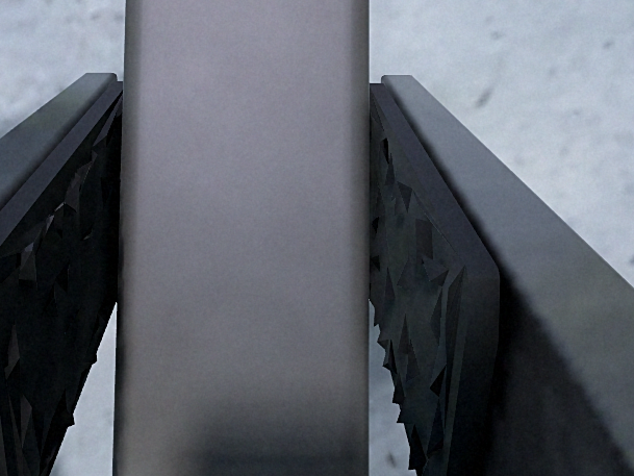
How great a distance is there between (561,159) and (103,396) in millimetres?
114

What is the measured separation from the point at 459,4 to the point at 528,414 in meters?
0.132

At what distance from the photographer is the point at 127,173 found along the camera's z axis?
0.252 ft

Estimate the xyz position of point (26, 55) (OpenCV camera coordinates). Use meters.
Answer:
(-0.062, -0.039, 0.149)

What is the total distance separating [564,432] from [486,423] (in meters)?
0.013

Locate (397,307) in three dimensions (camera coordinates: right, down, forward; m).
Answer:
(0.007, 0.006, 0.068)

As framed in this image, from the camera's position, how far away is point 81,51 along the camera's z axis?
0.493 ft

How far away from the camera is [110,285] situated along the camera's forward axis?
79 millimetres

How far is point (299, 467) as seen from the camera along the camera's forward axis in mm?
76

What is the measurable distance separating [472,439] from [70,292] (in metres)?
0.035

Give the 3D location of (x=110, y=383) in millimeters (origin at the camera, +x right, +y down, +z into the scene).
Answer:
(-46, 32, 163)

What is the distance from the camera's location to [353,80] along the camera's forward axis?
3.10 inches

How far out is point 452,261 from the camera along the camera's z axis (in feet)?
0.163

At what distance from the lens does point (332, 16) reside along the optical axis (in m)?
0.079

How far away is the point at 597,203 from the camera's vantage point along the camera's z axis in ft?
0.551

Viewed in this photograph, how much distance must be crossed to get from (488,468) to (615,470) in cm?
1.8

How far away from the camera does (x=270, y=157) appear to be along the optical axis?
0.078 m

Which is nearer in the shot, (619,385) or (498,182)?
(619,385)
